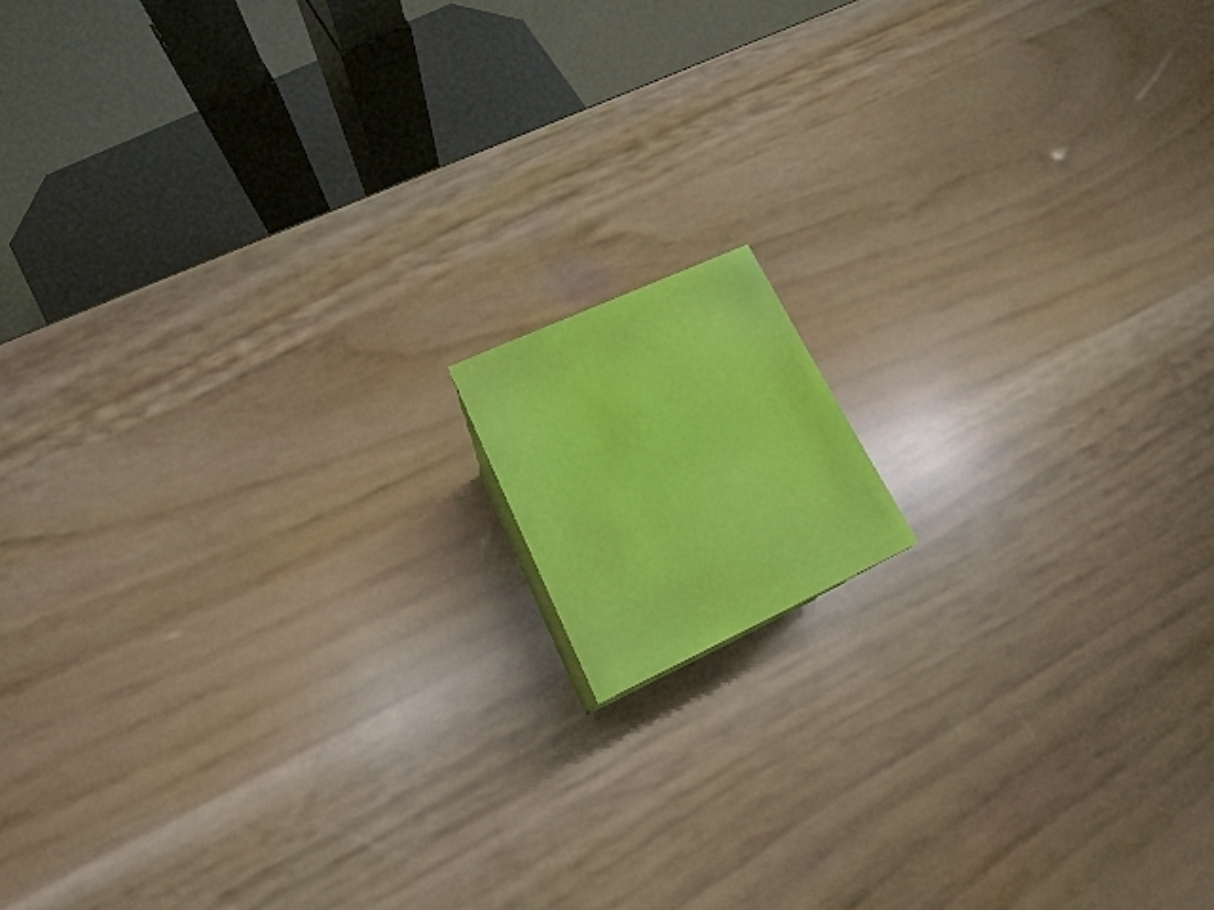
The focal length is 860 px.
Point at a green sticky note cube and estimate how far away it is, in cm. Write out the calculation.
Location: (740, 503)
Endpoints: (592, 308), (753, 631)
Size in the image = √((753 − 592)² + (631 − 308)²) = 361 px
Real size ≈ 5.5 cm
Depth = focal length × real size ÷ size in the image = 860 × 5.5 ÷ 361 = 13.1 cm
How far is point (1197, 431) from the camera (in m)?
0.19
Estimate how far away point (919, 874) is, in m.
0.16
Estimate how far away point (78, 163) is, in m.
0.91
